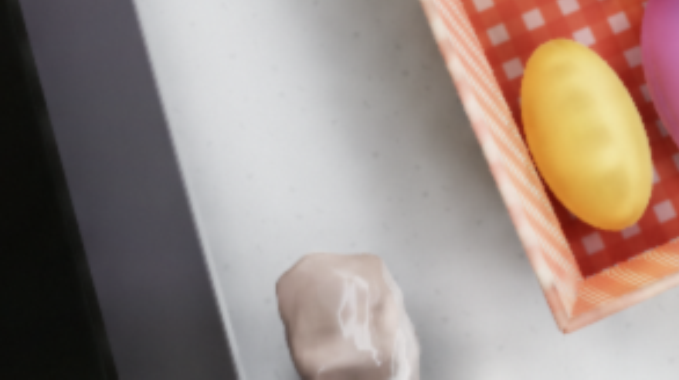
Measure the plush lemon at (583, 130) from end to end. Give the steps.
True span ≈ 5.3 cm
Endpoints: (540, 44), (630, 224)
Span in the image = √((630 − 540)² + (224 − 44)²) = 201 px
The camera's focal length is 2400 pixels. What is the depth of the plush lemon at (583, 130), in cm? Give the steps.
Distance from the camera = focal length × true span ÷ span in the image = 2400 × 5.3 ÷ 201 = 63.3 cm
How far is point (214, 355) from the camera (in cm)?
63.2
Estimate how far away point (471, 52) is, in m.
0.62
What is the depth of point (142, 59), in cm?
65.4
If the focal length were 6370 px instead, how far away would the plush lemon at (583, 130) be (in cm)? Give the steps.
Distance from the camera = focal length × true span ÷ span in the image = 6370 × 5.3 ÷ 201 = 168.0 cm
